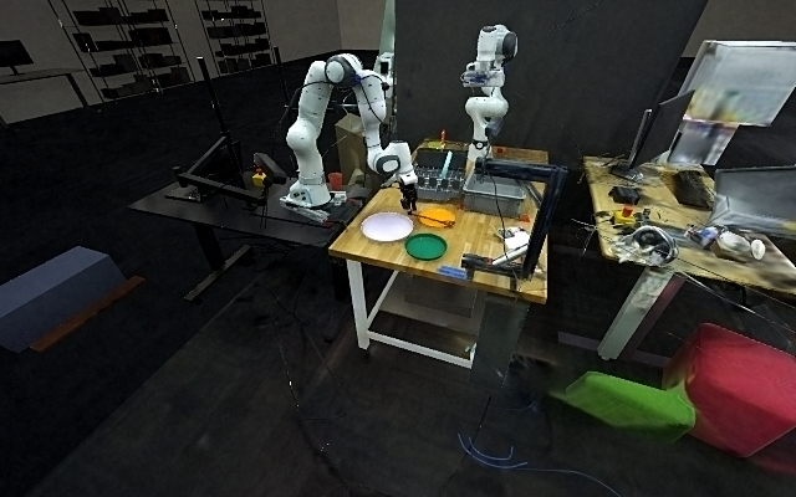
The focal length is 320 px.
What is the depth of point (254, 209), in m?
1.618
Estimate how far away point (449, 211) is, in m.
1.619
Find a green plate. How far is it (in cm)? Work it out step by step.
Pixel: (414, 247)
Opposite edges: (404, 247), (447, 247)
Size in pixels = 447 - 404 = 43 px
Physical size ~ 18.8 cm
Distance from the camera = focal length * physical size / size in pixels = 320 * 18.8 / 43 = 139.9 cm
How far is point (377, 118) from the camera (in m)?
1.293
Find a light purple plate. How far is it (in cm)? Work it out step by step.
Pixel: (386, 223)
Opposite edges: (360, 227), (412, 227)
Size in pixels = 412 - 360 = 52 px
Physical size ~ 24.8 cm
Distance from the camera = focal length * physical size / size in pixels = 320 * 24.8 / 52 = 152.6 cm
